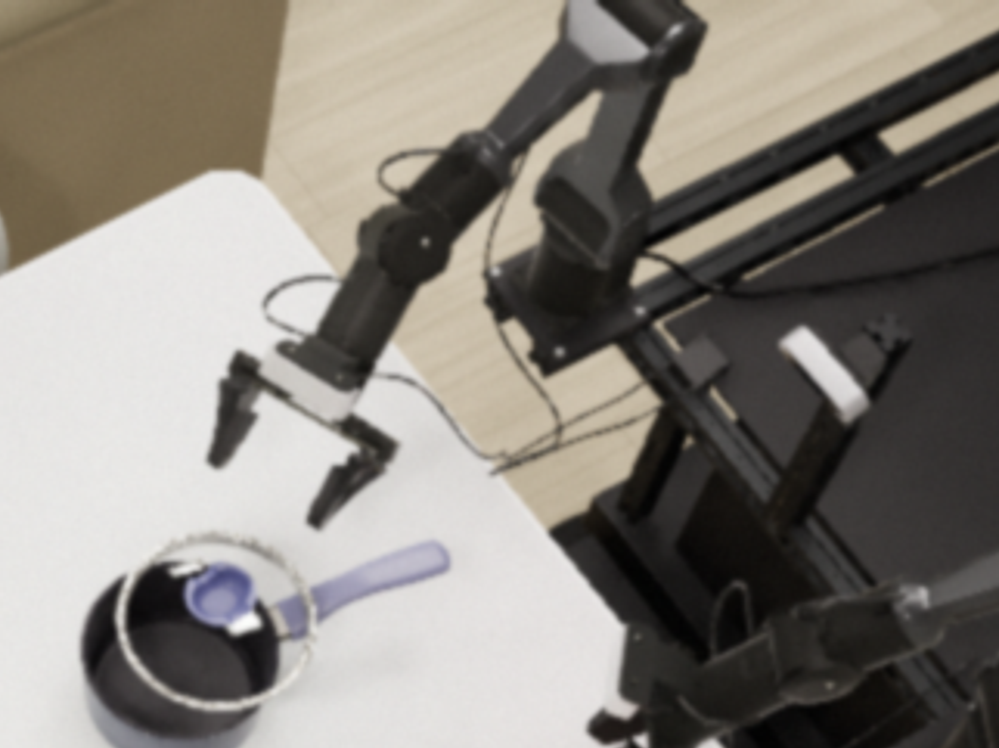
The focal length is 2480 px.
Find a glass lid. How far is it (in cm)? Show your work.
Position in the image: (228, 600)
Endpoints: (118, 620), (316, 620)
Apparent span = 316 - 118 = 198 px
Physical span ~ 16.5 cm
Distance = focal length * physical span / apparent span = 2480 * 16.5 / 198 = 206.7 cm
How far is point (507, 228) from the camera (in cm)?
332.3
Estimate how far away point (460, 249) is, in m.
3.30
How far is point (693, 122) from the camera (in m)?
3.42
